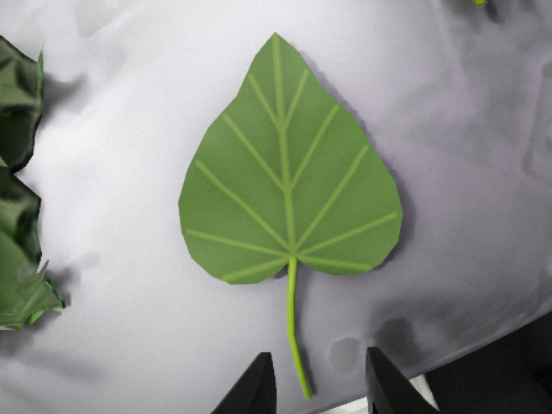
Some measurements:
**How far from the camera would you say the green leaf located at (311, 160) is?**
About 127 mm.

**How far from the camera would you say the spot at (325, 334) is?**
About 143 mm.

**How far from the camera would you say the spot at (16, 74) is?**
About 133 mm.

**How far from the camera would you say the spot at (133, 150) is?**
About 140 mm.

